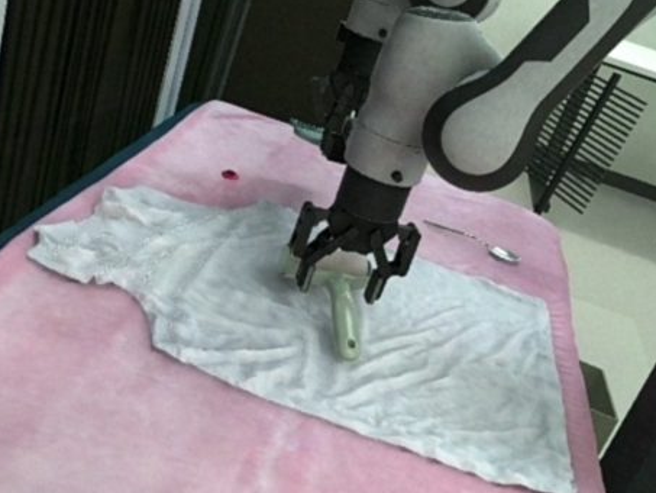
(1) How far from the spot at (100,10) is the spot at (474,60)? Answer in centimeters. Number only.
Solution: 85.5
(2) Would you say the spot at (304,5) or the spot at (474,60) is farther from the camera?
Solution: spot at (304,5)
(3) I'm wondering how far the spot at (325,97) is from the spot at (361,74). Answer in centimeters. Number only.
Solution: 131.6
